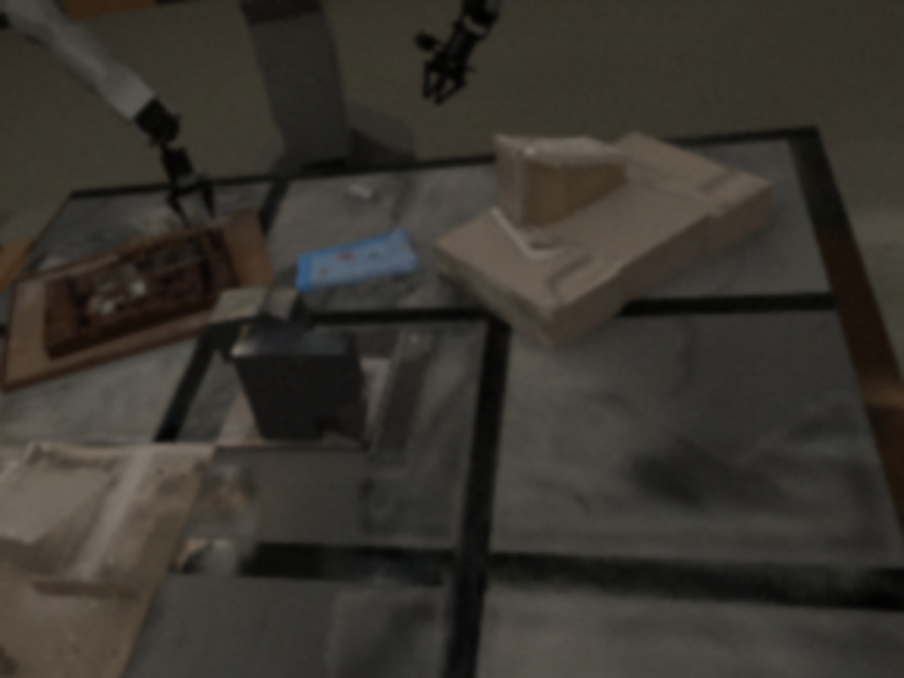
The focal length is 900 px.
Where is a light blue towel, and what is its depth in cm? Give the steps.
Location: (393, 252)
Edges: (298, 271), (414, 249)
Span in pixels = √((414 − 298)² + (271 − 249)²) = 118 px
Actual span ≈ 25.4 cm
Distance from the camera = focal length × actual span / span in pixels = 900 × 25.4 / 118 = 193.7 cm
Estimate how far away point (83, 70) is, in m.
1.947
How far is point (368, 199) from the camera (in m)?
2.132
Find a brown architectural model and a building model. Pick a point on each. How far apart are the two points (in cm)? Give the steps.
Brown architectural model: at (193, 284), depth ≈ 198.4 cm
Building model: at (271, 340), depth ≈ 149.1 cm
Offset across the image ≈ 25.5 cm
Depth offset = 198.4 − 149.1 = 49.3 cm
Distance = √(offset across the image² + depth offset²) = √(25.5² + 49.3²) = 55.5 cm
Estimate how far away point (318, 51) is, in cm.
220.7
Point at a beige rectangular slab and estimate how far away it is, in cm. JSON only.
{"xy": [1, 632], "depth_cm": 142.9}
